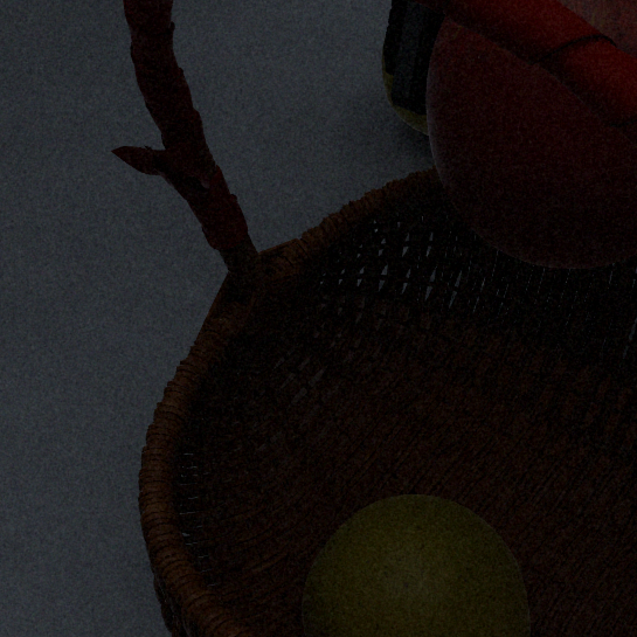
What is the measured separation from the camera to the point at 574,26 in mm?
180

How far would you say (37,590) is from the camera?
1.272 ft

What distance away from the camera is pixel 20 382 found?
0.443 metres

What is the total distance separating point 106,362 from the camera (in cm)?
44.1

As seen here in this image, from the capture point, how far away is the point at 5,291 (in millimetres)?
472

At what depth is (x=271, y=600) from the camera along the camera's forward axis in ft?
1.125

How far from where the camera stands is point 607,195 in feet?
0.772

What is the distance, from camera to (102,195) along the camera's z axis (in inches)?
19.53

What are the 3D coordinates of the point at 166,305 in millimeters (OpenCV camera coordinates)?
(-56, -5, 453)

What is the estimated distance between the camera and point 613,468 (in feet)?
1.196
